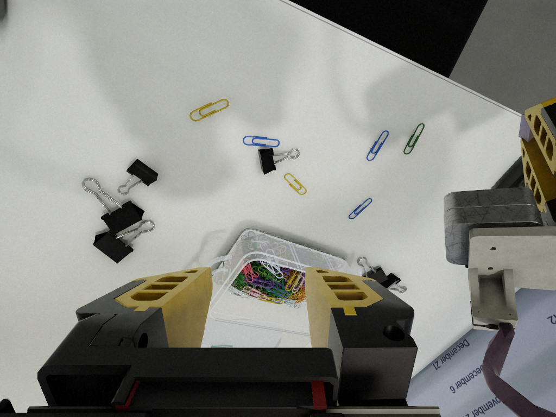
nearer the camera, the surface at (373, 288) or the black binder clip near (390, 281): the surface at (373, 288)
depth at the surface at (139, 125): 0.228 metres
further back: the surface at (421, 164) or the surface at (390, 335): the surface at (421, 164)
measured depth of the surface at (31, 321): 0.328 metres
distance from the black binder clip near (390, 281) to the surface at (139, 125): 0.330 metres
